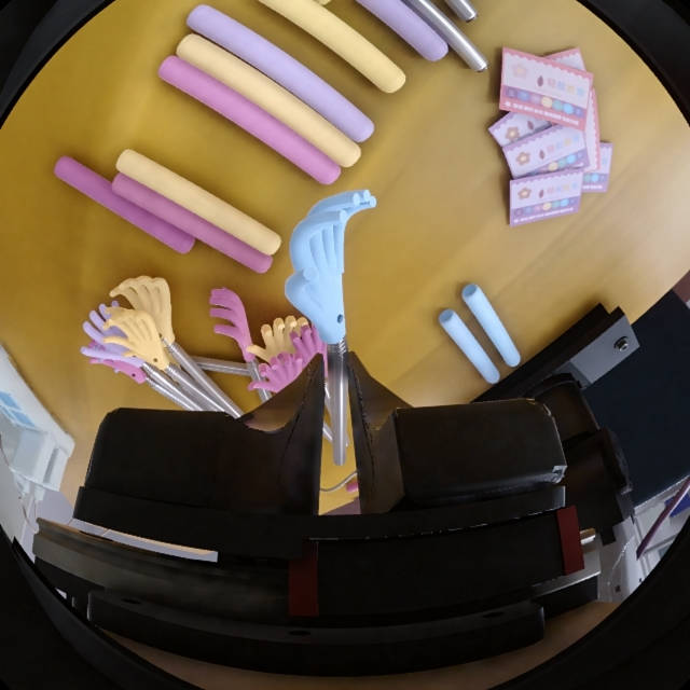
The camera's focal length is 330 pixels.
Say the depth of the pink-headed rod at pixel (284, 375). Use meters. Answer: 0.227 m
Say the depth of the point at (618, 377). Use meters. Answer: 0.573 m
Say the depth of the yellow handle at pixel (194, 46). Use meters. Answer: 0.089 m
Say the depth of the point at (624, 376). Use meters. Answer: 0.559 m
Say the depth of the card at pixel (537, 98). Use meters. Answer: 0.112 m
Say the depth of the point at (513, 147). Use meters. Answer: 0.136 m
